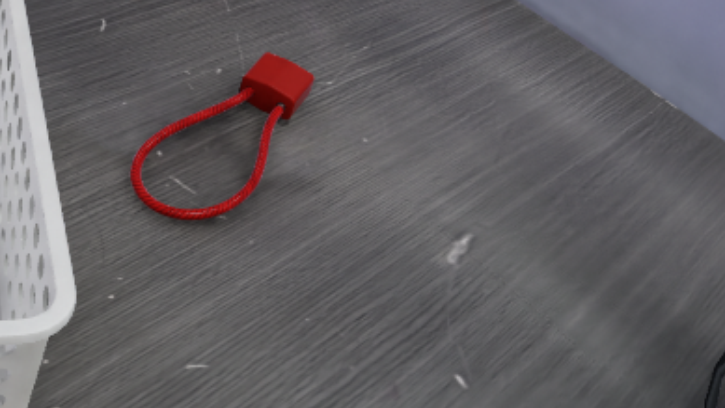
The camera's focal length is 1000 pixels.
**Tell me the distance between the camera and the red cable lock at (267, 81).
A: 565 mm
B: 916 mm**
A

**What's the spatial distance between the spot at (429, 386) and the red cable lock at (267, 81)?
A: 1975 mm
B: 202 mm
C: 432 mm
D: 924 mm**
B

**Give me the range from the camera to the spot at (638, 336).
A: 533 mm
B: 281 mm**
A

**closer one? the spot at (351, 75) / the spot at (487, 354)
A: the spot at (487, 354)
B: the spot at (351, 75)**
A

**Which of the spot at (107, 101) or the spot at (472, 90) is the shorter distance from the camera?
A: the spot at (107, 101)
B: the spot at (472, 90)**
A

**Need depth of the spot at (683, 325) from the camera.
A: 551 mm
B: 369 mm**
A

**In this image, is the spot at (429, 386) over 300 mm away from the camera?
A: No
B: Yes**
B

